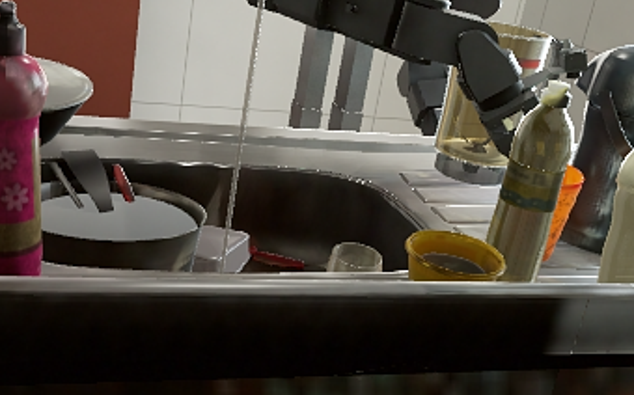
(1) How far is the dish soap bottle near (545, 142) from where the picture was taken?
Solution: Approximately 31.8 in.
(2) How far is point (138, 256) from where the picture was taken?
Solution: Approximately 33.6 in.
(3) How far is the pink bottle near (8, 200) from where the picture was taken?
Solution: Approximately 25.4 in.
